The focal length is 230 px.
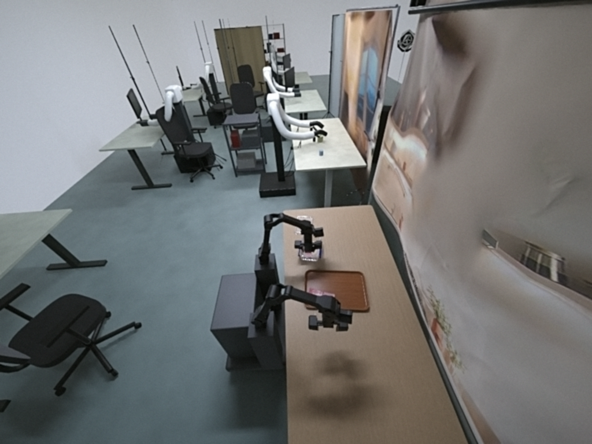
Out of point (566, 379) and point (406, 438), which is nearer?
point (566, 379)

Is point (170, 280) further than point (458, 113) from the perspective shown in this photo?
Yes

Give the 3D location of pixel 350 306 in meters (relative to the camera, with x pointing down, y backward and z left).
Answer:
(0.499, -1.336, -0.318)

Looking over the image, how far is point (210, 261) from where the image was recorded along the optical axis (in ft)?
8.50

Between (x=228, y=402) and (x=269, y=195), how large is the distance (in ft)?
8.05

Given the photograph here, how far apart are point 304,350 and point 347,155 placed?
2220mm

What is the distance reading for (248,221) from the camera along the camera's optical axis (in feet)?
10.07

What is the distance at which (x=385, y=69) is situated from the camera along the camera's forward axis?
208.3 cm

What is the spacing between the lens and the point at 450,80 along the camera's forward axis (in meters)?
1.00

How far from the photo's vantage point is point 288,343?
3.956 feet

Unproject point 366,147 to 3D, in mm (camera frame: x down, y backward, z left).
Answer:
(-892, -2724, -850)

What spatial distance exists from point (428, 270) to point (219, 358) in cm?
170.7

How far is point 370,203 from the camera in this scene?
7.101 ft

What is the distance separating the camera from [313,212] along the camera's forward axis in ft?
6.54

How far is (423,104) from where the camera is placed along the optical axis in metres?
1.23

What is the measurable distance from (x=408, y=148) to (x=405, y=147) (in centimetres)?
5.5

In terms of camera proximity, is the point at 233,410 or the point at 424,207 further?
the point at 233,410
